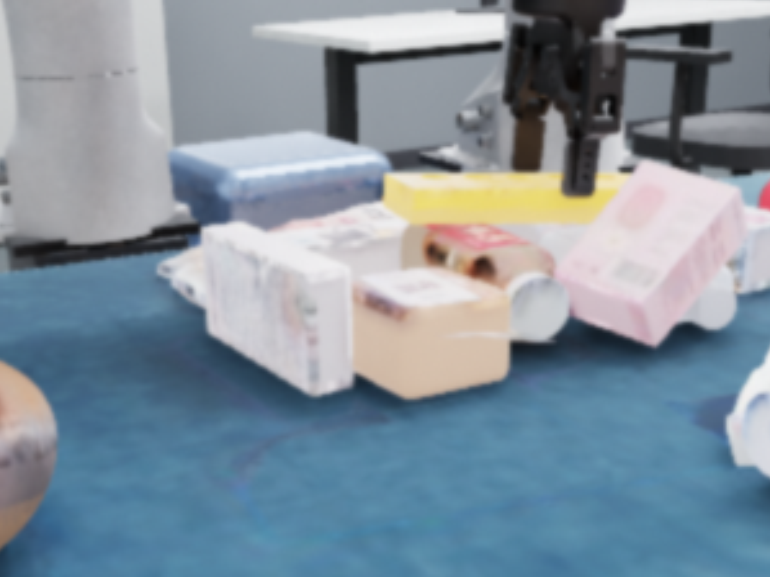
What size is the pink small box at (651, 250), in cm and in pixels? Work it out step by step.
Physical size ~ 11.2 cm
Endpoints: (592, 324), (710, 179)
Size in pixels = sqrt((710 - 592)**2 + (324 - 179)**2) = 187 px
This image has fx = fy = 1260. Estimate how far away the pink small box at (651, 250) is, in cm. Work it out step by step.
Distance = focal length * physical size / size in pixels = 1260 * 11.2 / 187 = 75.5 cm
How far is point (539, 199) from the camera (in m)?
0.86
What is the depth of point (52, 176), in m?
1.10
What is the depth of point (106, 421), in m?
0.71
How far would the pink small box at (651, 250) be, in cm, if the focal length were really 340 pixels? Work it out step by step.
Distance = focal length * physical size / size in pixels = 340 * 11.2 / 187 = 20.4 cm
